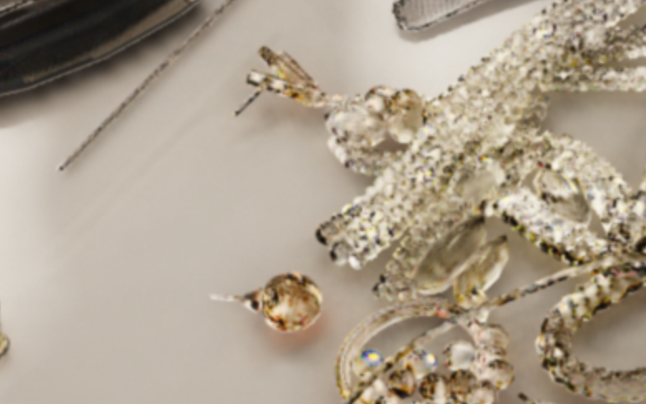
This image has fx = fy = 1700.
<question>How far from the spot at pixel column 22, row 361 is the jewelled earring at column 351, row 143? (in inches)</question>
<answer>Approx. 2 inches.</answer>
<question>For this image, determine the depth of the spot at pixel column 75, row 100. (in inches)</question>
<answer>Approx. 11 inches.</answer>
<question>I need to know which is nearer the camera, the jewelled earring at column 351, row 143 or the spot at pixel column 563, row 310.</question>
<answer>The spot at pixel column 563, row 310.</answer>
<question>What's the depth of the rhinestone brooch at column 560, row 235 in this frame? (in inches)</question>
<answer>Approx. 9 inches.</answer>
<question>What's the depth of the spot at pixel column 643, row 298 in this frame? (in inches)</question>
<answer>Approx. 9 inches.</answer>
